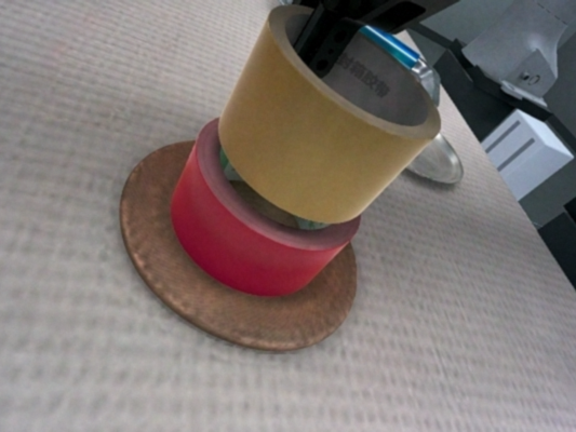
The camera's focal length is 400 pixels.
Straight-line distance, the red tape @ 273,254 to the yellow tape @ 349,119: 7.5 cm.
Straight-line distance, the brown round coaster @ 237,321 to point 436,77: 56.7 cm.
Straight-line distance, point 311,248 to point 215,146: 7.3 cm.
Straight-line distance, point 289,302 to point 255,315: 2.4 cm.
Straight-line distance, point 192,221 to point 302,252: 5.8 cm.
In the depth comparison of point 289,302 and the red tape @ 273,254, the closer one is the red tape @ 273,254.
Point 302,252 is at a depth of 19.4 cm.
